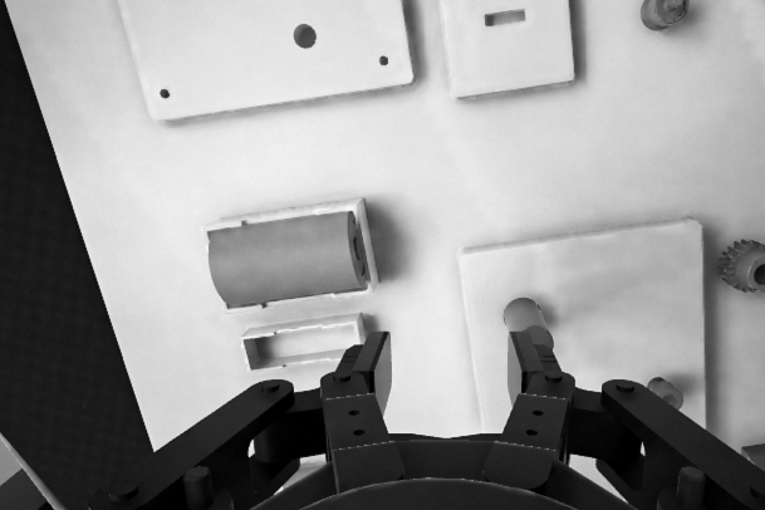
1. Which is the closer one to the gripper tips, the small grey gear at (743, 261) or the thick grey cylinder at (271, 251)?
the thick grey cylinder
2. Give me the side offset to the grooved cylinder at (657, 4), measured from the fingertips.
8.0 centimeters right
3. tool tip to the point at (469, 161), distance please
approximately 9.6 centimeters
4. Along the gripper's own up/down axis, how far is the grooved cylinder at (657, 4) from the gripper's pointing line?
12.4 centimeters up
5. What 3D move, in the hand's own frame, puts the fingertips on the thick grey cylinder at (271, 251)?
7.1 centimeters left; 3.1 centimeters up; 3.9 centimeters forward
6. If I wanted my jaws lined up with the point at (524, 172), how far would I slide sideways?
3.2 centimeters right
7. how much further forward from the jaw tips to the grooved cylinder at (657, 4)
approximately 5.9 centimeters
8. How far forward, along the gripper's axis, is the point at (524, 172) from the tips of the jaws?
approximately 7.2 centimeters
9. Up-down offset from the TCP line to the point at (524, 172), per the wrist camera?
5.9 centimeters up
